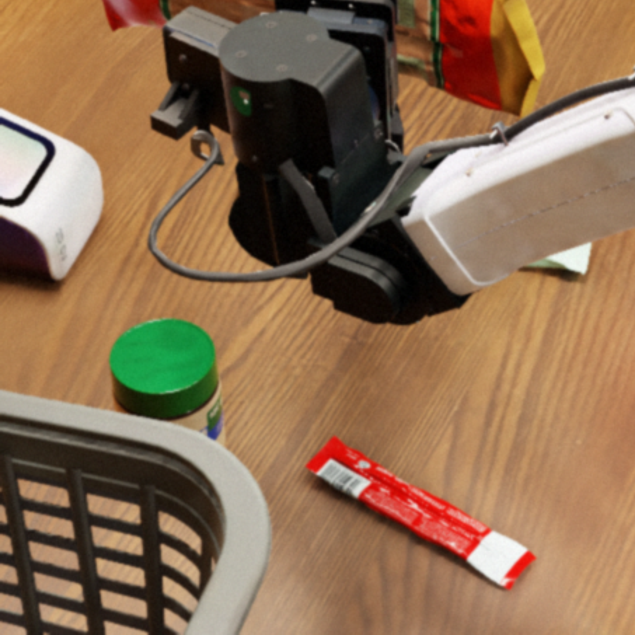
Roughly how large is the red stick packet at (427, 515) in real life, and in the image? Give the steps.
True span ≈ 15.2 cm
Edge pixels: (318, 451), (522, 571)
Span in the image = √((522 - 318)² + (571 - 451)²) = 237 px
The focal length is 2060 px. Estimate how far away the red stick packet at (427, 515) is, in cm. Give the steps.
Distance = focal length × true span / span in the image = 2060 × 15.2 / 237 = 132.1 cm
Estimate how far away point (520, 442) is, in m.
1.310
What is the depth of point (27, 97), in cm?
157.8
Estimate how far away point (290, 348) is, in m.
1.376
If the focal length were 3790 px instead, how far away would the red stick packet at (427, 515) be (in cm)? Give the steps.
Distance = focal length × true span / span in the image = 3790 × 15.2 / 237 = 243.1 cm
